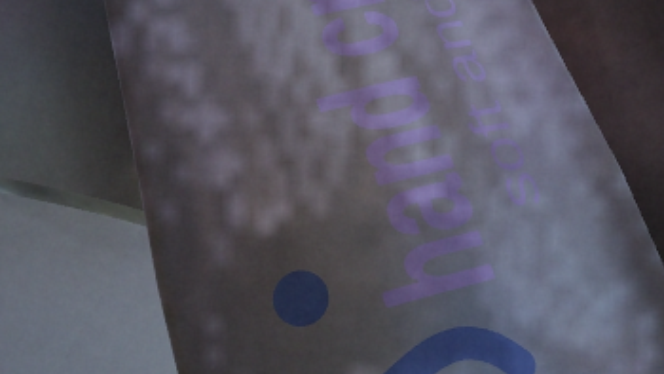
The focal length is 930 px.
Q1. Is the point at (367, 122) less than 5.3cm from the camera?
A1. no

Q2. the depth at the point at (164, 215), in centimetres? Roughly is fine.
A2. 12cm

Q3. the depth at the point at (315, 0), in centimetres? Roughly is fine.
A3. 13cm

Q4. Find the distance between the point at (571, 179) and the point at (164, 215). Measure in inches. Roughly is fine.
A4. 2in

